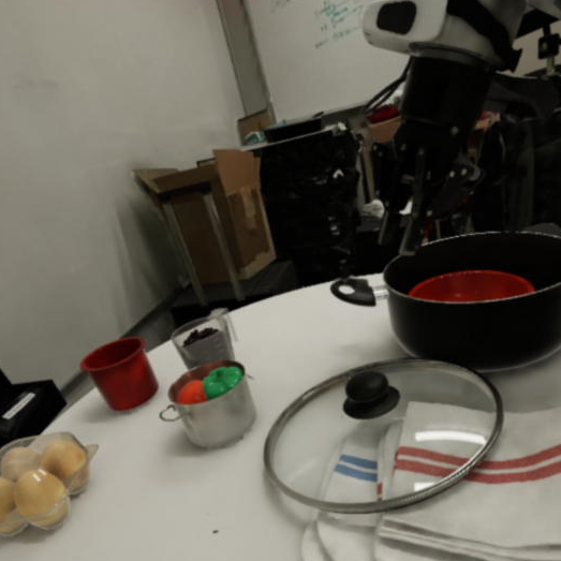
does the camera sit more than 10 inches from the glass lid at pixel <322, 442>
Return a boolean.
true
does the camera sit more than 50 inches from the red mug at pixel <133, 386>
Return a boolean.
false
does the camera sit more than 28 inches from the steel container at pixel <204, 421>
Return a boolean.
false
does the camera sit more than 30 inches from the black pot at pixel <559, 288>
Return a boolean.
false
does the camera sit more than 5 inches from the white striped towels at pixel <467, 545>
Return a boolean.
true
